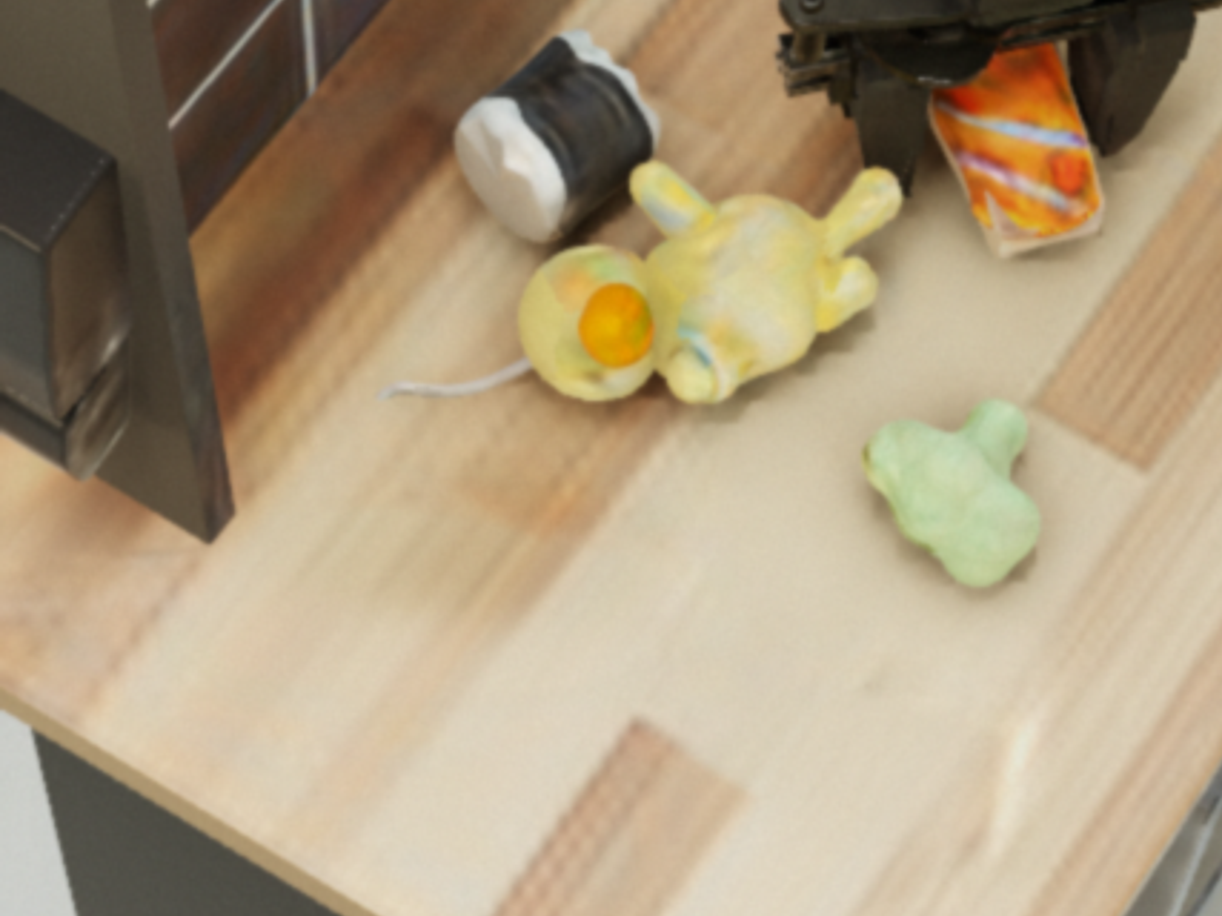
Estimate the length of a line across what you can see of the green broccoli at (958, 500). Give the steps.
Actual size ≈ 3.4 cm
Edges: (941, 429), (979, 586)
Apparent size = √((979 − 941)² + (586 − 429)²) = 162 px
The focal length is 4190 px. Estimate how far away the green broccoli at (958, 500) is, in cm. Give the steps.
Distance from the camera = focal length × actual size ÷ apparent size = 4190 × 3.4 ÷ 162 = 87.9 cm
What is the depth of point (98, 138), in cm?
74.3
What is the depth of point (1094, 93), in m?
0.897
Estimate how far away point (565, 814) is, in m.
0.843
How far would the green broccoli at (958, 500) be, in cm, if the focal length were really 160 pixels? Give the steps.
Distance from the camera = focal length × actual size ÷ apparent size = 160 × 3.4 ÷ 162 = 3.4 cm
